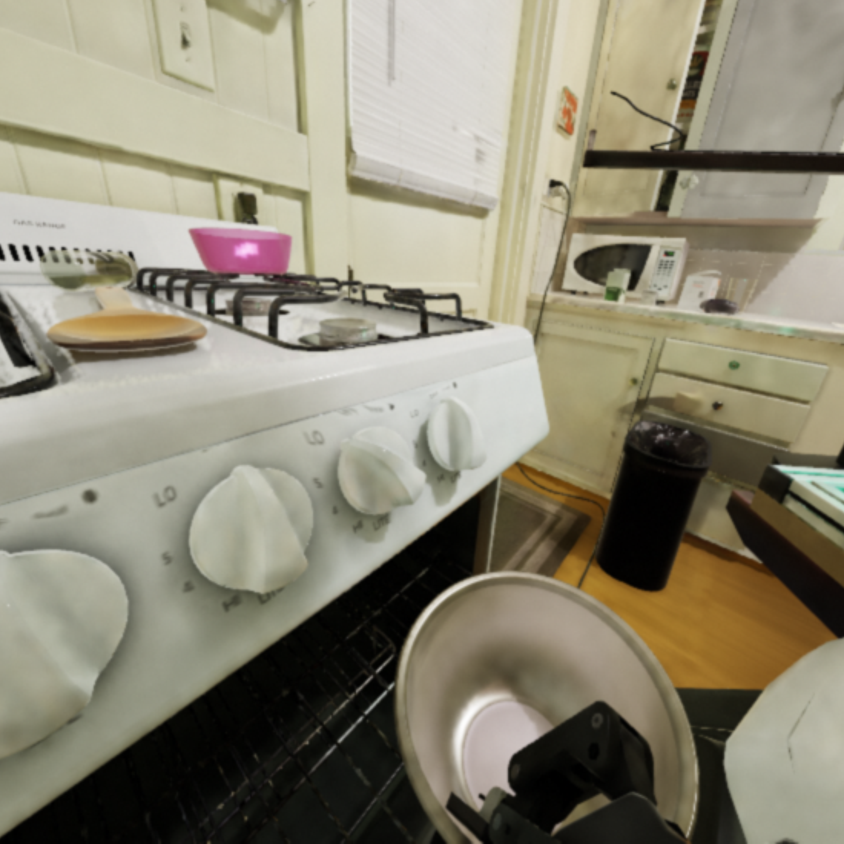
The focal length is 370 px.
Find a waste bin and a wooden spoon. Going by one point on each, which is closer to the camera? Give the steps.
Waste bin: pixel (648, 554), depth ≈ 120.3 cm
Wooden spoon: pixel (126, 333), depth ≈ 22.5 cm
Comparison: 22.5 < 120.3
Closer to the camera: wooden spoon
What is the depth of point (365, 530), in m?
0.21
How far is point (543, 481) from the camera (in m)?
1.84
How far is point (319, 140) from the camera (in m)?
0.73
